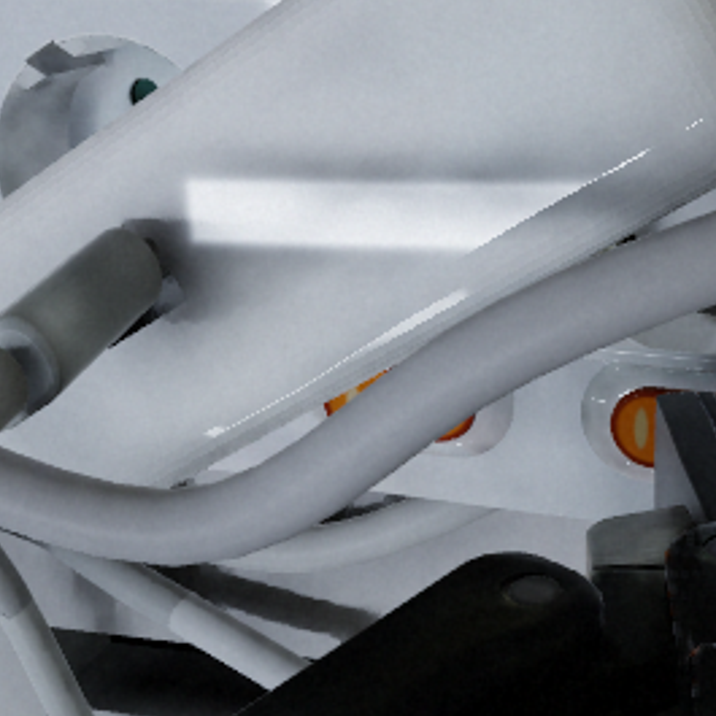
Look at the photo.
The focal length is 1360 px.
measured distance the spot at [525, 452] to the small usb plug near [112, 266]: 102 mm.
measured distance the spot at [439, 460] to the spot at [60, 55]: 81 mm.
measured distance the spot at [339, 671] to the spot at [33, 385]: 32 mm.
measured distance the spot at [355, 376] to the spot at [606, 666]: 33 mm.
